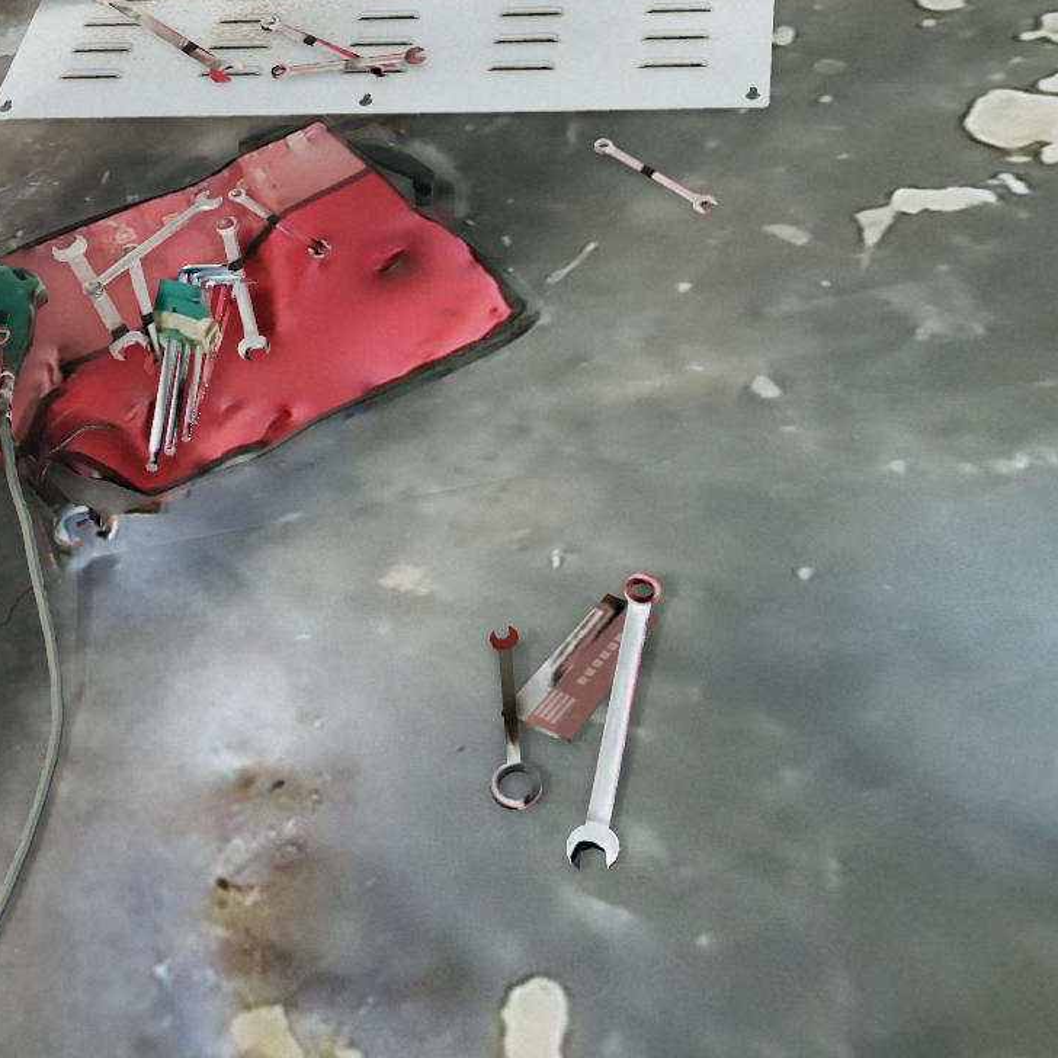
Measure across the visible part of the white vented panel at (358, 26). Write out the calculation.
True size: about 68.2 cm
Edge pixels: (27, 31), (772, 20)
Size in the image = sqrt((772 - 27)^2 + (31 - 20)^2) = 745 px
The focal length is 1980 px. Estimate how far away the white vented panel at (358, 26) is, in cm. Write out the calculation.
Distance from the camera = focal length * true size / size in the image = 1980 * 68.2 / 745 = 181.3 cm
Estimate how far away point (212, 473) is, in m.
1.428
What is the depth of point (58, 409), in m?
1.492
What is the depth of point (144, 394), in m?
1.491
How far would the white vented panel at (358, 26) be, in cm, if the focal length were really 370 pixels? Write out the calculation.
Distance from the camera = focal length * true size / size in the image = 370 * 68.2 / 745 = 33.9 cm
